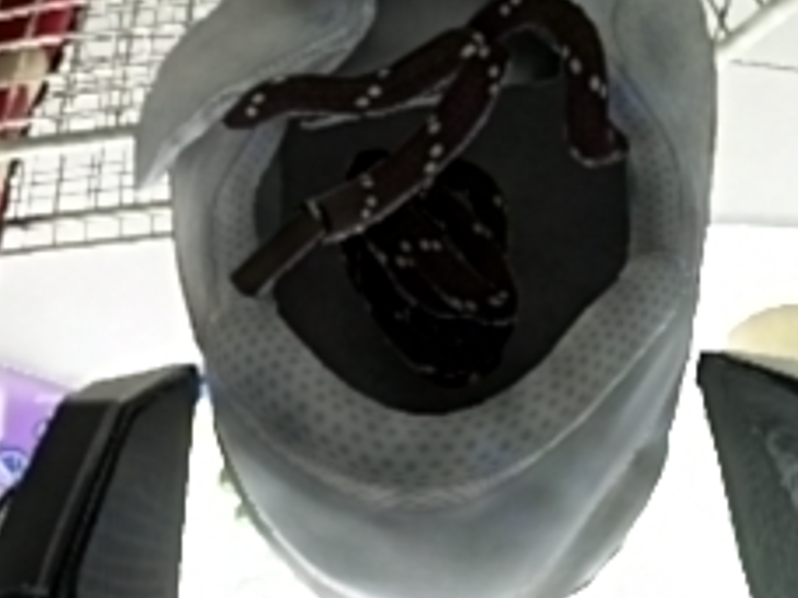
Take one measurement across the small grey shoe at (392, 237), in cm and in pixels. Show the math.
Real size ≈ 5.8 cm
Opposite edges: (172, 237), (710, 237)
Size in the image = 710 - 172 = 538 px
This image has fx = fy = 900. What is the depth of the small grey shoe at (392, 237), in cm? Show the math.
Depth = focal length * real size / size in the image = 900 * 5.8 / 538 = 9.7 cm
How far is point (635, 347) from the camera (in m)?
0.069
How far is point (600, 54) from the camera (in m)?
0.078
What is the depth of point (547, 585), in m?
0.088
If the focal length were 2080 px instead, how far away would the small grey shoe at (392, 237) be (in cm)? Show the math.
Depth = focal length * real size / size in the image = 2080 * 5.8 / 538 = 22.4 cm
